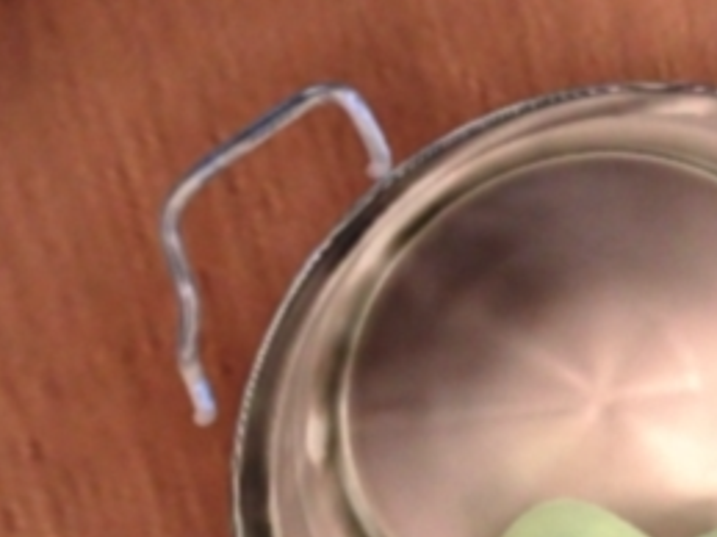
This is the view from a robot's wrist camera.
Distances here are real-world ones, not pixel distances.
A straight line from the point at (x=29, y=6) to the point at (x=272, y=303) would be five centimetres long.
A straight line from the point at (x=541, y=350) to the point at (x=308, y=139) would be four centimetres long.
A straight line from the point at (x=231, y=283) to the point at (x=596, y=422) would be six centimetres long.
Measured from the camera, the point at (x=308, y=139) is fourteen centimetres away.
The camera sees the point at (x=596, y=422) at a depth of fifteen centimetres.
